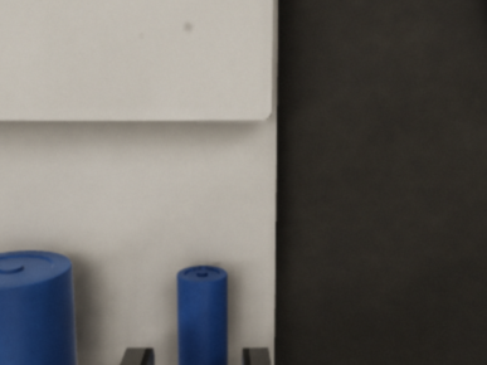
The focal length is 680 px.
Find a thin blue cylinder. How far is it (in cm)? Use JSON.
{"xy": [205, 348], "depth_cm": 19.0}
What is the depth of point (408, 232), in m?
0.208
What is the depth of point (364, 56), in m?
0.201
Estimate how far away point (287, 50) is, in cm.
20.1
